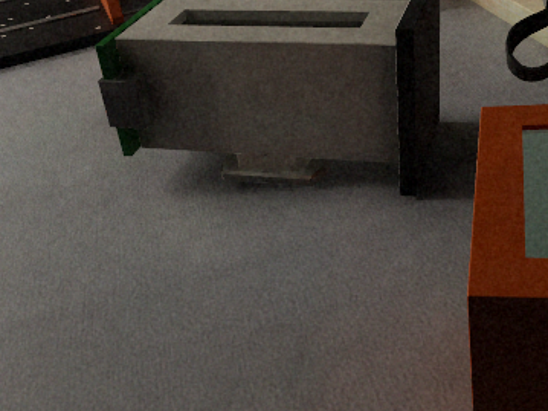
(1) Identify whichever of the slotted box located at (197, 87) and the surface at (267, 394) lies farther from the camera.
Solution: The slotted box located at (197, 87).
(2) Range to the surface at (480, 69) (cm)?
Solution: 29.7 centimetres.
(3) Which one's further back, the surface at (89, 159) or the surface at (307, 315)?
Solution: The surface at (89, 159).
